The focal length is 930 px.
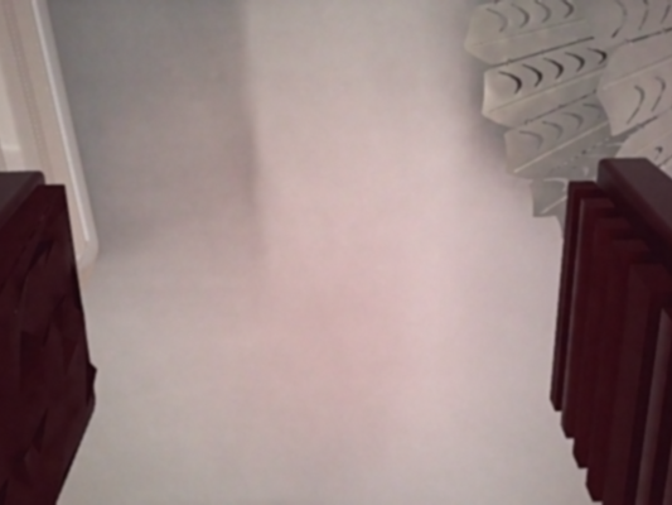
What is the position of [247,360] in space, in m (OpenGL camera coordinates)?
(-0.023, -0.028, -0.239)

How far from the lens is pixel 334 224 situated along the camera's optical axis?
215 mm

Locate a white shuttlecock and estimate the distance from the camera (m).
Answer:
(631, 61), 0.133 m

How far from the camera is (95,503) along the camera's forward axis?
272mm

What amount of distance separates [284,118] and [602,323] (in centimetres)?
14.1

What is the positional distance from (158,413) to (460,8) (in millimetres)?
134

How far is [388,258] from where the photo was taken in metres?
0.219

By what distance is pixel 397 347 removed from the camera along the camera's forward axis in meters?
0.234

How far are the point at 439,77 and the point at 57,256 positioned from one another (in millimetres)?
135

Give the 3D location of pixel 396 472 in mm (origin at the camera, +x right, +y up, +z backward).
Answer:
(17, -61, -260)

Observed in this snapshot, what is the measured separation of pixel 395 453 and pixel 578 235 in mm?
193

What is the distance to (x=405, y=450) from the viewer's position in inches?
10.02

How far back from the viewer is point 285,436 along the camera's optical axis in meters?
0.253

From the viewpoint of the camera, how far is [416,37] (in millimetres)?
189

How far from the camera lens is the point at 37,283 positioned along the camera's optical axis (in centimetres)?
6.5

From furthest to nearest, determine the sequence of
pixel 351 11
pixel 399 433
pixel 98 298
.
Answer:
pixel 399 433 → pixel 98 298 → pixel 351 11

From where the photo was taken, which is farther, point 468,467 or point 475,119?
point 468,467

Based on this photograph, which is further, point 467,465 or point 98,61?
point 467,465
